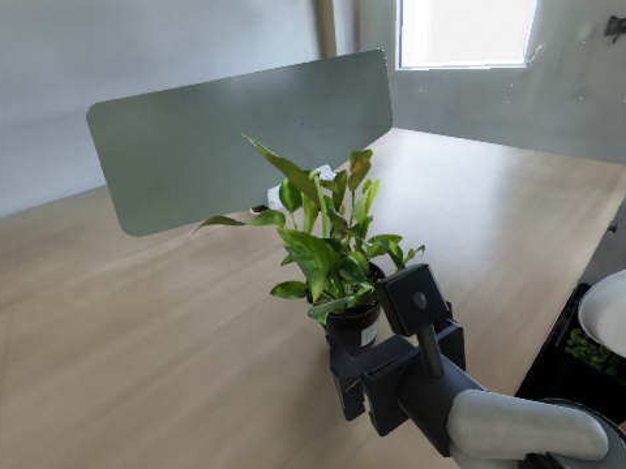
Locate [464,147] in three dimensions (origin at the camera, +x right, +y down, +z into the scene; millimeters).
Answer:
(498, -281, 868)

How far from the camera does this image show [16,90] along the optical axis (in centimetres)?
84.8

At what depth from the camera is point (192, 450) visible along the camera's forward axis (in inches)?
11.98

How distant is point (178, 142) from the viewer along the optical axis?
546 millimetres

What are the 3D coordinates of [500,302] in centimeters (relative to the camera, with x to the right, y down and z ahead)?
(27.2, 9.9, 38.2)

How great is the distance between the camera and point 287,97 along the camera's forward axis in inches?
25.27

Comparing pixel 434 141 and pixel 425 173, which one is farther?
pixel 434 141

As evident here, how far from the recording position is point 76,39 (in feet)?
2.867

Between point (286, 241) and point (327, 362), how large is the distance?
195mm

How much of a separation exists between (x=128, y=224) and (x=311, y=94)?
0.479 meters

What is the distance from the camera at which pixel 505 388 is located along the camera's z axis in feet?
0.962

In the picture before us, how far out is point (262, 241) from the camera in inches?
23.60

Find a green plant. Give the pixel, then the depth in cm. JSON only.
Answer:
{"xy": [354, 315], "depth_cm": 28.3}

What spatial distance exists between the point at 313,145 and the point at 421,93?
748 mm

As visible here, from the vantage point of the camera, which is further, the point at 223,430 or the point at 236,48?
the point at 236,48

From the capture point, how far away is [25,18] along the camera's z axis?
2.650 feet

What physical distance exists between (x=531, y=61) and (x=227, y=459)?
4.057ft

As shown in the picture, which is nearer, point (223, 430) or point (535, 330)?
point (223, 430)
